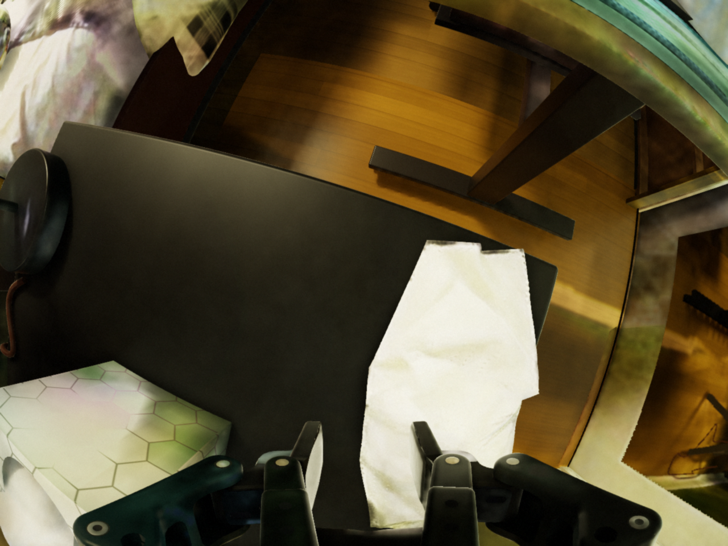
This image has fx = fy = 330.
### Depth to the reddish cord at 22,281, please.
The reddish cord at 22,281 sits about 191 mm away.

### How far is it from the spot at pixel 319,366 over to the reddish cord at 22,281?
~304 mm

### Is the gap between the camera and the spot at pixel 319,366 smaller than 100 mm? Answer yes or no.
no

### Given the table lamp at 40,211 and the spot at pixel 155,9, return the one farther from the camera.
The spot at pixel 155,9, it's more distant.

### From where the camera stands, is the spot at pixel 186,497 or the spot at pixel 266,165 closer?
The spot at pixel 186,497 is nearer.

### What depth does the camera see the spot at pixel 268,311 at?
197 mm from the camera.

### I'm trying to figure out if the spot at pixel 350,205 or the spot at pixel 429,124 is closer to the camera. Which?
The spot at pixel 350,205 is closer.

